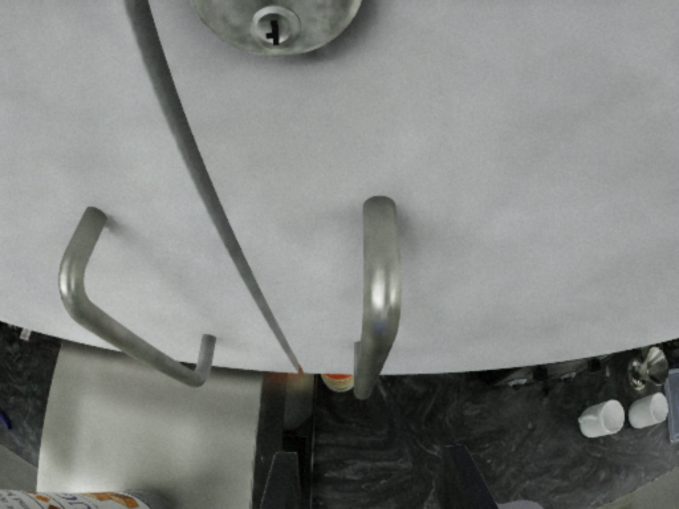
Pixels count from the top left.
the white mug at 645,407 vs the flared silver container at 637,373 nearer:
white mug
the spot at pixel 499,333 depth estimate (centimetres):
15
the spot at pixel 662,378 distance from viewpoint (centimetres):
51
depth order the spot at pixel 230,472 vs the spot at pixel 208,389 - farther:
spot at pixel 208,389
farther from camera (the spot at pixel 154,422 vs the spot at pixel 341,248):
spot at pixel 154,422
